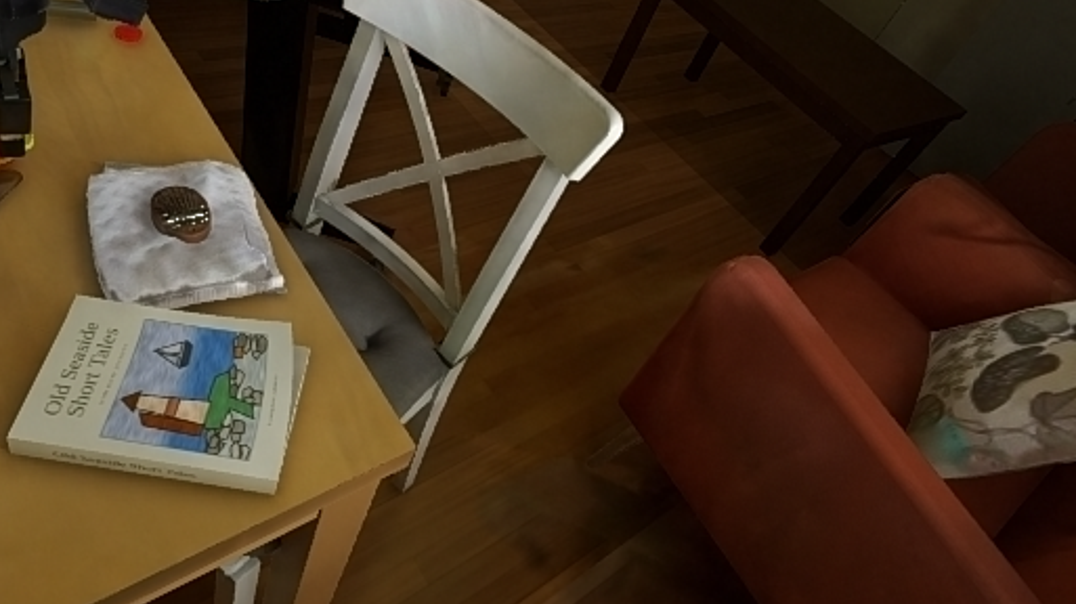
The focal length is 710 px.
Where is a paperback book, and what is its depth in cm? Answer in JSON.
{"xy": [189, 422], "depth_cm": 56.3}
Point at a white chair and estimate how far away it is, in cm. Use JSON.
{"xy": [386, 3], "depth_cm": 92.2}
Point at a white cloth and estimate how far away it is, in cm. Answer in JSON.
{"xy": [248, 256], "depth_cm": 68.8}
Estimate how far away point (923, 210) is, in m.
1.453
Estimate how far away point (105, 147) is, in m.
0.769
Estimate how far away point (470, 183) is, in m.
2.092
